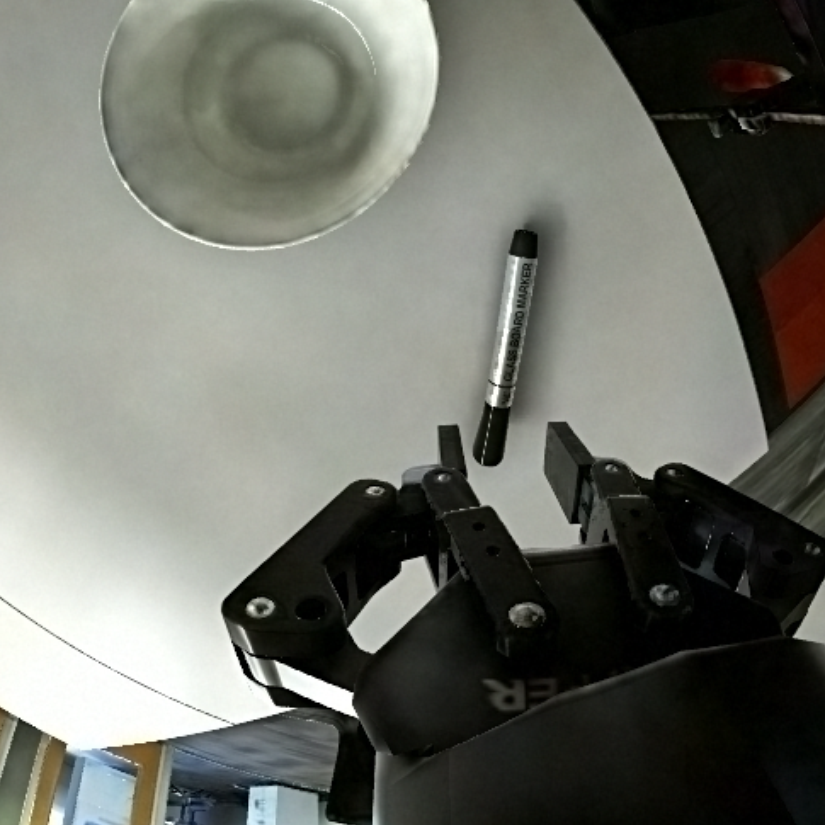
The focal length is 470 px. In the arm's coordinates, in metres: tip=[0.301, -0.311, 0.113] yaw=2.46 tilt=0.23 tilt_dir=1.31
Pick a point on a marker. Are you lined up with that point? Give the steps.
Marker: pixel (516, 276)
Where the gripper would land: (456, 338)
Offset right in the image ≈ 0.028 m
Offset up in the image ≈ 0.039 m
Image right, in the arm's axes = (cos(yaw), sin(yaw)) = (cos(2.46), sin(2.46)) = (-0.777, 0.630)
Image up, in the arm's axes = (-sin(yaw), cos(yaw)) = (-0.630, -0.777)
Move = offset right × image right + offset up × image up = 0.028 × (-0.777, 0.630) + 0.039 × (-0.630, -0.777) = (-0.046, -0.013) m
Target = tip + move = (0.301, -0.311) + (-0.046, -0.013) = (0.255, -0.324) m
Distance to move = √((-0.046)² + (-0.013)²) = 0.048 m
Lined up (within 0.02 m)? 0.048 ≥ 0.02, so no
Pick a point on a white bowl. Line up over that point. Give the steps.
White bowl: pixel (312, 102)
Where the gripper would land: (456, 338)
Offset right in the image ≈ -0.067 m
Offset up in the image ≈ 0.127 m
Image right, in the arm's axes = (cos(yaw), sin(yaw)) = (cos(2.46), sin(2.46)) = (-0.777, 0.630)
Image up, in the arm's axes = (-sin(yaw), cos(yaw)) = (-0.630, -0.777)
Move = offset right × image right + offset up × image up = -0.067 × (-0.777, 0.630) + 0.127 × (-0.630, -0.777) = (-0.028, -0.141) m
Target = tip + move = (0.301, -0.311) + (-0.028, -0.141) = (0.273, -0.452) m
Distance to move = √((-0.028)² + (-0.141)²) = 0.144 m
Lined up already (within 0.02 m)? 0.144 ≥ 0.02, so no
